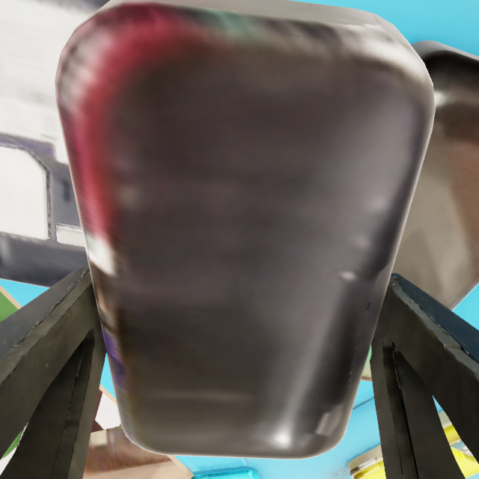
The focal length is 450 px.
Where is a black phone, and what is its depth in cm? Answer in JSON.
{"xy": [246, 177], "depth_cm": 6.8}
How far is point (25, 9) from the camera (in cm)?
9.9
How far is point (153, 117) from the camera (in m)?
0.06
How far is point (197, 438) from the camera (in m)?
0.12
